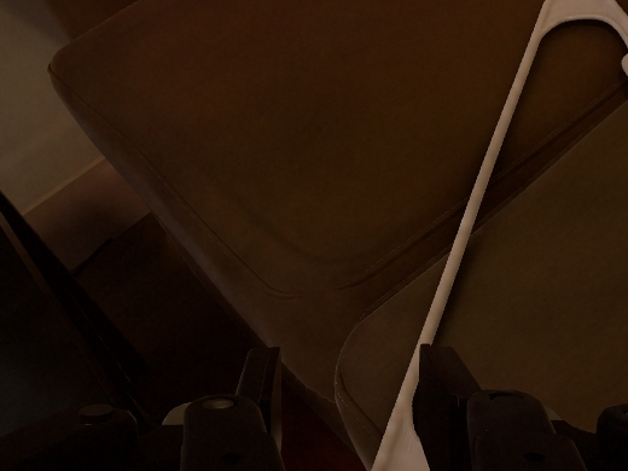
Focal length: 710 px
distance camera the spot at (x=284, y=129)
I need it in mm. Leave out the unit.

507

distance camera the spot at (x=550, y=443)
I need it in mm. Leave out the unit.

83

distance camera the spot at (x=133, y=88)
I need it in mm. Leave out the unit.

665

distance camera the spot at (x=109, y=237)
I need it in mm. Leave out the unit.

1336

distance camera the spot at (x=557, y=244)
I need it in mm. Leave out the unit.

361

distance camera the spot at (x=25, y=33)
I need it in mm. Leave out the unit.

1180

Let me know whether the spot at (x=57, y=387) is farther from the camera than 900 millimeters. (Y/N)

N.

